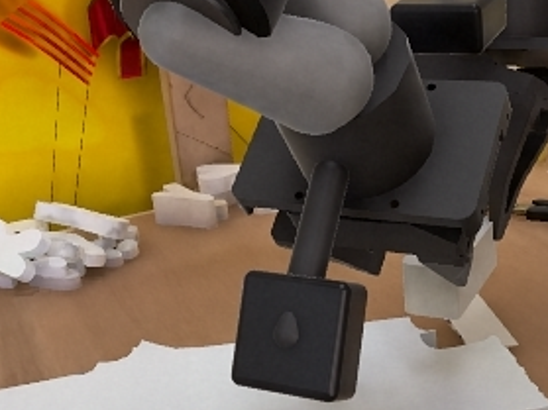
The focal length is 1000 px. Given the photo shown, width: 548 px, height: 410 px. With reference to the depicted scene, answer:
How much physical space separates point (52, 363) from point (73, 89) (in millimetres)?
314

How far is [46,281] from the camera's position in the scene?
0.696 meters

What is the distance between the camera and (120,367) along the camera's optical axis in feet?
1.731

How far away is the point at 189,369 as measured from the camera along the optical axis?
0.519 metres

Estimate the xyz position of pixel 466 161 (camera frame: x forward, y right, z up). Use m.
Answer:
(0.377, 0.073, 0.016)

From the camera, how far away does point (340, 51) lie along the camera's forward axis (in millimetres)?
337

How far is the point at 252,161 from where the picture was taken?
1.358 feet

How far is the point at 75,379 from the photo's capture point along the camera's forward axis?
520mm

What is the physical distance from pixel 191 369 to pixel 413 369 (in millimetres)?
114

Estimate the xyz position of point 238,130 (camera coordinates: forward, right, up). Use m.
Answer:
(0.911, -0.032, 0.068)

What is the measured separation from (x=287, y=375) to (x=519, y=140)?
20.8 centimetres

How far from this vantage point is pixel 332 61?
33.4 centimetres

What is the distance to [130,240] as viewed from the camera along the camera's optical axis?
0.750 m

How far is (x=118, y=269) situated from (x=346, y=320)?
40.1 centimetres

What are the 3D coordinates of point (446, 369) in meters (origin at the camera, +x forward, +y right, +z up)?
(0.494, 0.085, -0.082)

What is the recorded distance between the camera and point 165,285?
686mm
